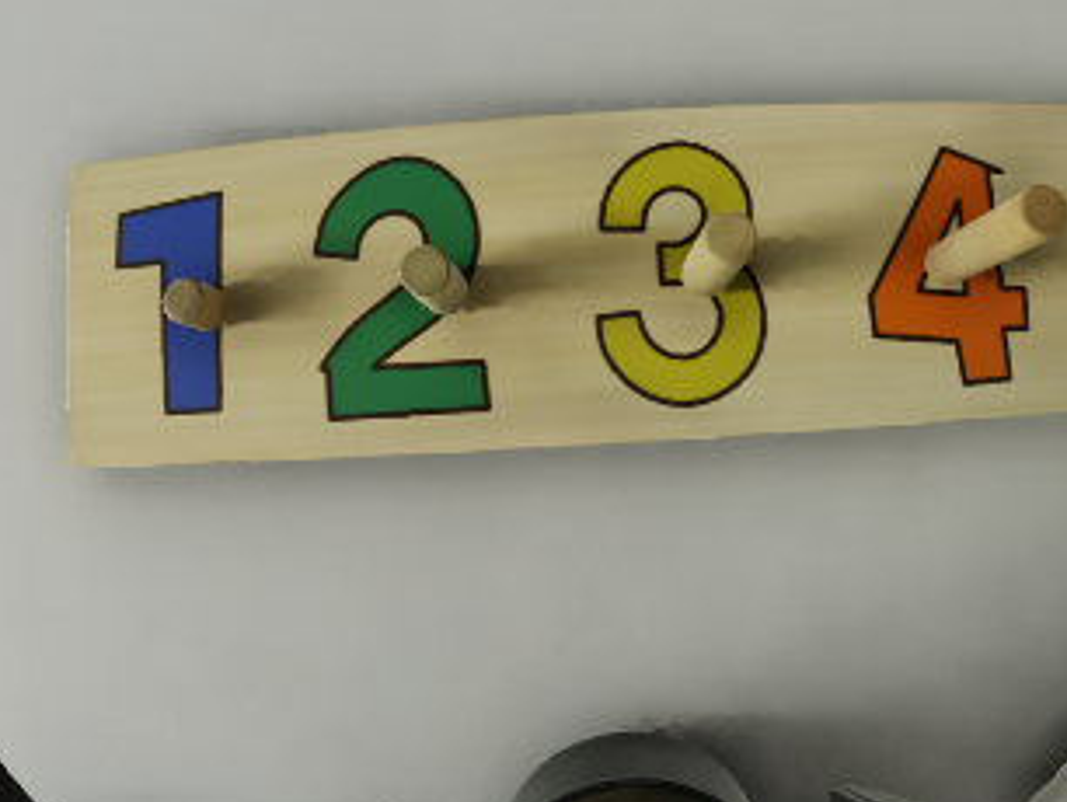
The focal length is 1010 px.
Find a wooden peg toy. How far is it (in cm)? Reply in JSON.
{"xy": [298, 280], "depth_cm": 16.3}
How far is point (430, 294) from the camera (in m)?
0.140
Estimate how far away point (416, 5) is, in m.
0.179
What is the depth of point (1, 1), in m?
0.184
